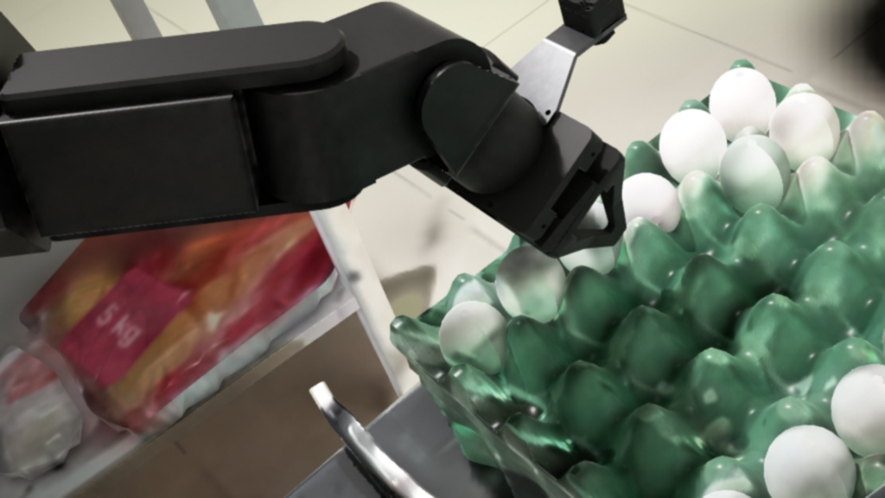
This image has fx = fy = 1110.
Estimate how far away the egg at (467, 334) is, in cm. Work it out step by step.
Real size ≈ 3.9 cm
Opposite edges: (440, 330), (507, 341)
Size in the image = √((507 − 440)² + (341 − 330)²) = 68 px
Depth = focal length × real size ÷ size in the image = 1110 × 3.9 ÷ 68 = 63.7 cm
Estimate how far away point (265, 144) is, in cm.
50.0
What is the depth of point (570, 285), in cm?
65.6
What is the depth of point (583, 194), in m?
0.585
